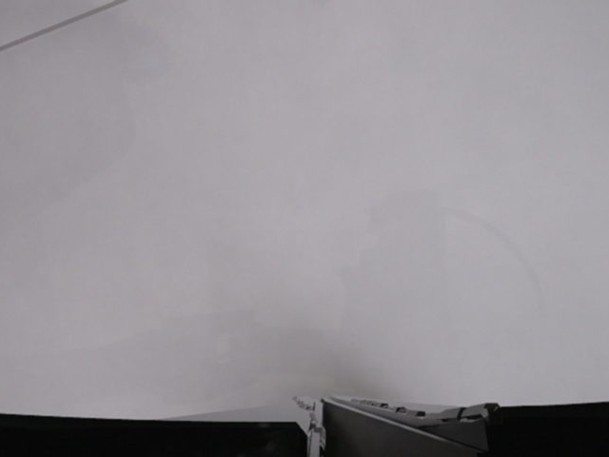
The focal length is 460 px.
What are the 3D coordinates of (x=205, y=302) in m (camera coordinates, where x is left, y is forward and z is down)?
(0.037, 0.169, 0.027)

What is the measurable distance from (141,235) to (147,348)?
0.140 feet

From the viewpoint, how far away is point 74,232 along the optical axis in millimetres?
182

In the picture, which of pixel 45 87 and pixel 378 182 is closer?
pixel 378 182

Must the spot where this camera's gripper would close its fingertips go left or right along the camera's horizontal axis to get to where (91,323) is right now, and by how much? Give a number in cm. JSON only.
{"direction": "left", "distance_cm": 8.4}

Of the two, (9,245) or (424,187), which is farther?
(9,245)

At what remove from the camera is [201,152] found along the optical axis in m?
0.18

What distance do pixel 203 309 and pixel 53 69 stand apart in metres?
0.12

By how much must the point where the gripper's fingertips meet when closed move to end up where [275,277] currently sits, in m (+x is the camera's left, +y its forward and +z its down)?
(0.013, 0.087, -0.010)

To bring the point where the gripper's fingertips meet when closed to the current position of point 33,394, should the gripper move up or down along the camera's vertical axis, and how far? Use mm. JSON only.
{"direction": "down", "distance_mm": 37}

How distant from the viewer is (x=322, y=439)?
2.4cm

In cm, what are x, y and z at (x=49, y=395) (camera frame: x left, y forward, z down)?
(9.8, 17.6, 6.4)

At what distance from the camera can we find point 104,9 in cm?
19.0

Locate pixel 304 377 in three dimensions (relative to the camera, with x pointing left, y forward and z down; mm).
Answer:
(0, 160, 52)

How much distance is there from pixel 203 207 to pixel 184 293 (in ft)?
0.11

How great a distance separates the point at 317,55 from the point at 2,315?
6.32 inches

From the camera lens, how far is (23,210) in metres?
0.19

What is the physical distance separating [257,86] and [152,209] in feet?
0.20

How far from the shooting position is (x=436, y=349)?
0.504 ft

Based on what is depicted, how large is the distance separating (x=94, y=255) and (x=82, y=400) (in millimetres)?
55

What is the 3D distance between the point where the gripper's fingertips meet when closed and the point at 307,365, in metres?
0.08

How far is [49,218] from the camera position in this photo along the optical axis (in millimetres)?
184

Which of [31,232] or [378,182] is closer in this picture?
[378,182]

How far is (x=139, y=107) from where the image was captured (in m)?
0.18

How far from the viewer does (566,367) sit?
14.6 cm
